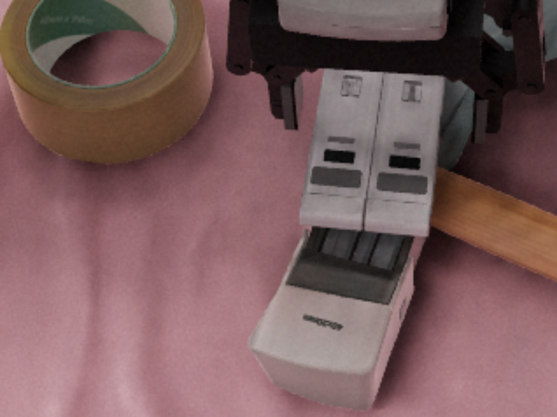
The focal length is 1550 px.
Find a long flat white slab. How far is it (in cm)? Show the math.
Position in the image: (366, 153)
Opposite edges: (312, 144), (437, 157)
Apparent span = √((437 - 312)² + (157 - 144)²) = 126 px
Physical span ≈ 6.1 cm
Distance from the camera = focal length × physical span / apparent span = 1550 × 6.1 / 126 = 75.0 cm
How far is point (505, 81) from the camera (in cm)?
72.1
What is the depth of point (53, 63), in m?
0.861
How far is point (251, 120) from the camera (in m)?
0.831
